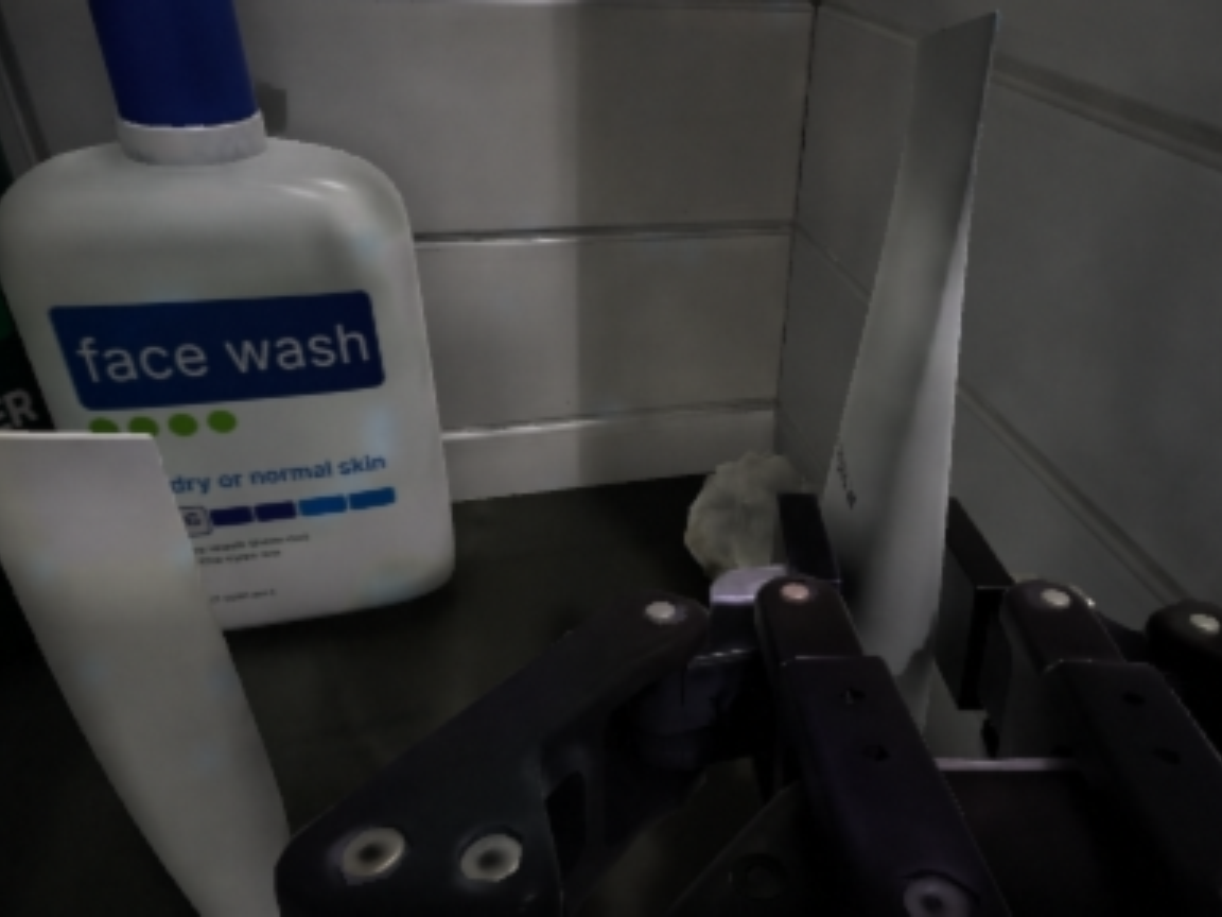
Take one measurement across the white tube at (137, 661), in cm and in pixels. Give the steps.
Actual size ≈ 3.0 cm
Endpoints: (63, 696), (219, 623)
Size in the image = √((219 − 63)² + (696 − 623)²) = 172 px
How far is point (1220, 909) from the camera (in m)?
0.070
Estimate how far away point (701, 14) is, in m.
0.286
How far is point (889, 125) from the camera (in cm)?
25.4
